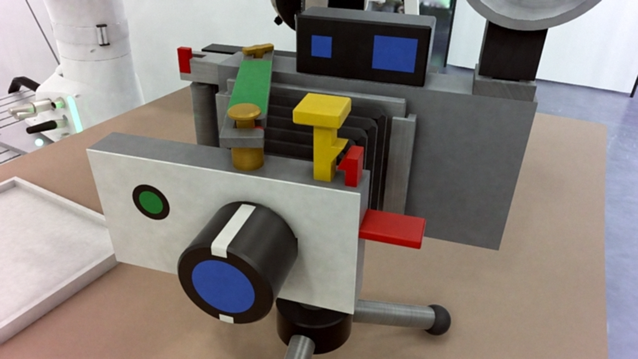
[INFO] the grey rectangular plate located at (x=181, y=194)–the lens located at (x=260, y=261) distance: 1.8 inches
[INFO] camera-to-pixel (x=83, y=121) distance: 31.2 inches
[INFO] the lens located at (x=260, y=261) range from camera: 5.9 inches
[INFO] pixel (x=629, y=342) depth beyond the grey rectangular plate located at (x=181, y=194): 50.4 inches
[INFO] pixel (x=301, y=32) range from camera: 8.3 inches
[INFO] estimated depth of pixel (x=590, y=308): 14.2 inches
[INFO] pixel (x=266, y=313) z-depth: 6.1 inches
